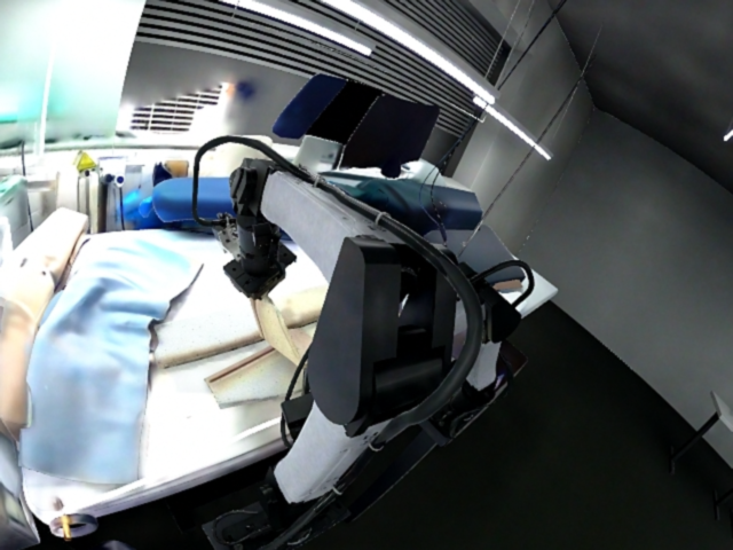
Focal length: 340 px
- Is the spot at pixel column 326, row 465 more in the foreground than the light blue fabric panel at column 71, row 426? Answer yes or no.
- yes
- I want to know how far the folded fabric at column 228, row 337 is from the camera.
- approximately 27.1 in
- Please report the distance between the lens and the tape roll at column 80, row 517.
- approximately 10.8 in
- Tell me whether the spot at pixel column 89, row 425 is closer to the camera than the spot at pixel column 444, row 250. Answer yes or no.
- no
- Which is farther out, the spot at pixel column 10, row 332 or the spot at pixel column 146, row 329?
- the spot at pixel column 146, row 329
- The spot at pixel column 360, row 330 and the spot at pixel column 124, row 410: which one is nearer to the camera?
- the spot at pixel column 360, row 330
